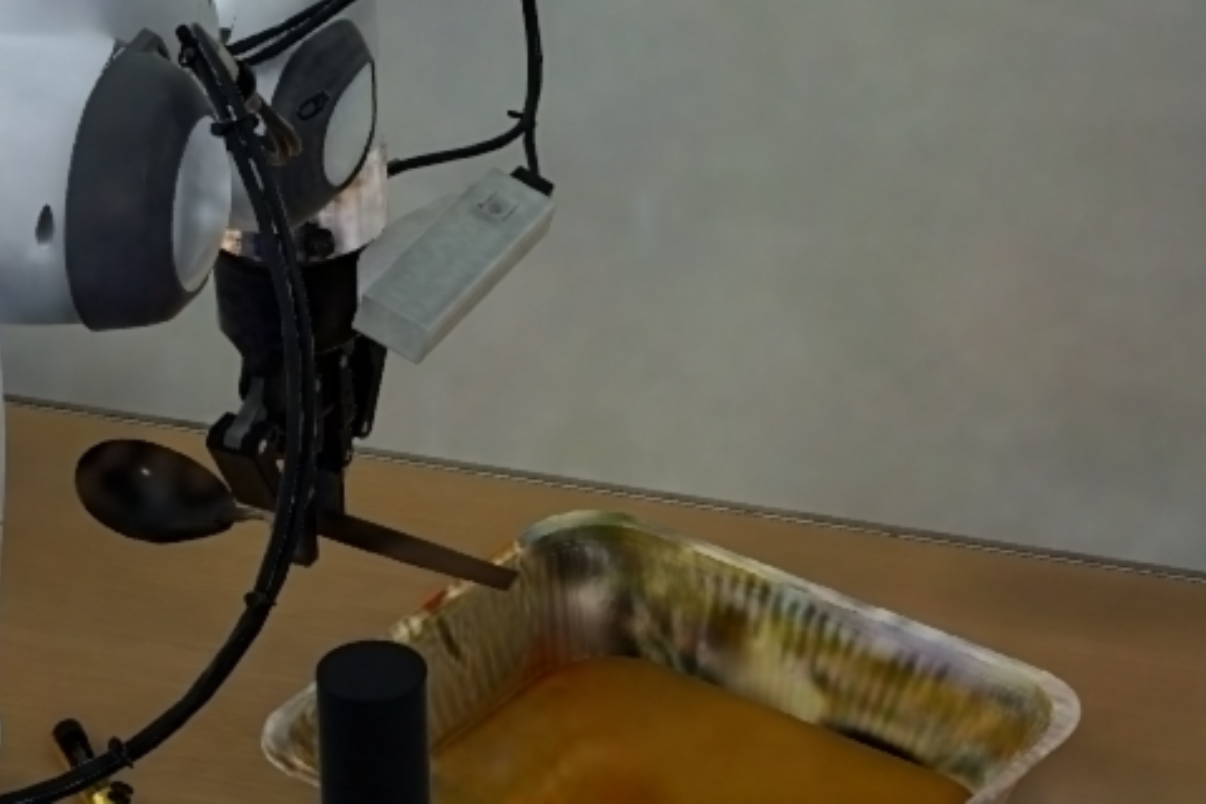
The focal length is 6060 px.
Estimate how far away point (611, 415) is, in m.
3.197
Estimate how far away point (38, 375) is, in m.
3.303
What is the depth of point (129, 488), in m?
2.966
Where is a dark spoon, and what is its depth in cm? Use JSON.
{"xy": [182, 486], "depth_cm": 297.3}
